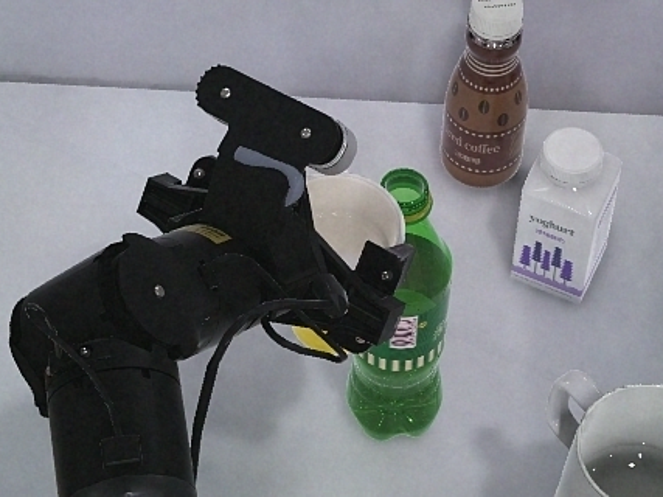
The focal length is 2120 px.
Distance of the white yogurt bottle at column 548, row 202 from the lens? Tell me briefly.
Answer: 4.5 ft from the camera.
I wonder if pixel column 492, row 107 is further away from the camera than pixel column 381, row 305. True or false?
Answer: True
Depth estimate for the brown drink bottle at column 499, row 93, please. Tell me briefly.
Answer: 4.6 ft from the camera.
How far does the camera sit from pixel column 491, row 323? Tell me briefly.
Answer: Depth: 4.7 ft.
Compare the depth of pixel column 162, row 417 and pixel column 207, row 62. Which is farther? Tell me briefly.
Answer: pixel column 207, row 62
